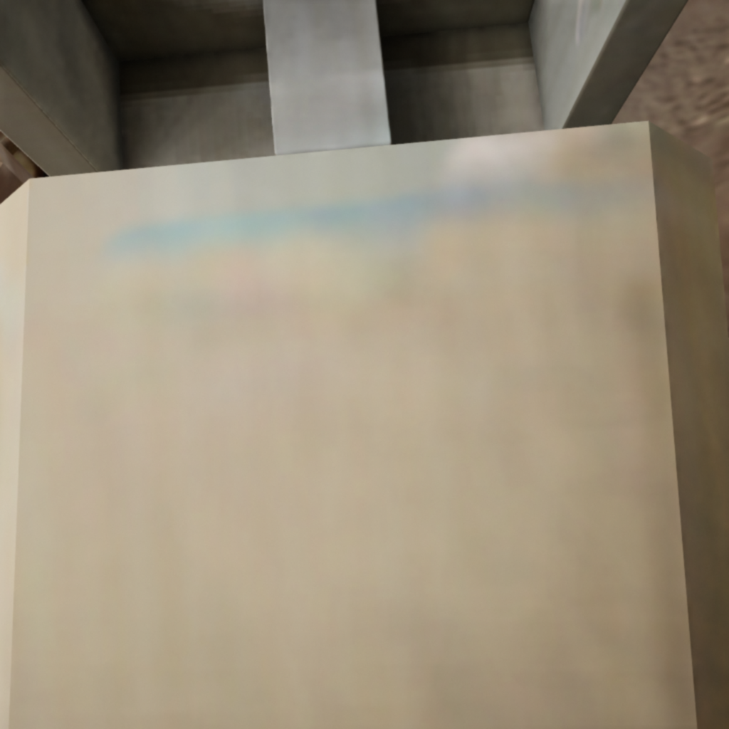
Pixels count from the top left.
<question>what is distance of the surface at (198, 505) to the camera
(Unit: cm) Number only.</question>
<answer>6.1</answer>
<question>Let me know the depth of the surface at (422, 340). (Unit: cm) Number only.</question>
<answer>6.3</answer>
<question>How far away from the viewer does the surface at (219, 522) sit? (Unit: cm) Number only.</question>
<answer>6.1</answer>
